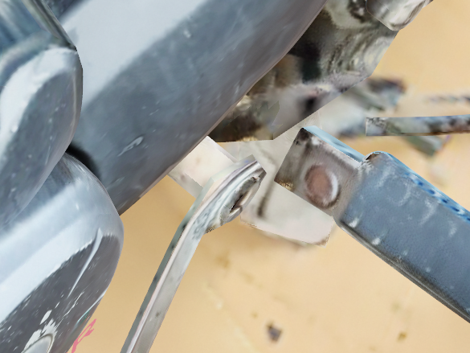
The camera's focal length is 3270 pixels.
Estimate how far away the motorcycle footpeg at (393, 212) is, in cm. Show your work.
Real span ≈ 3.2 cm
Edges: (368, 249), (420, 176)
Apparent span = √((420 - 368)² + (249 - 176)²) = 90 px
Depth = focal length · real span / apparent span = 3270 · 3.2 / 90 = 116.3 cm
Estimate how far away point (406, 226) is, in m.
1.154
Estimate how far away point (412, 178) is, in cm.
116.0
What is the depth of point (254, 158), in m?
1.142
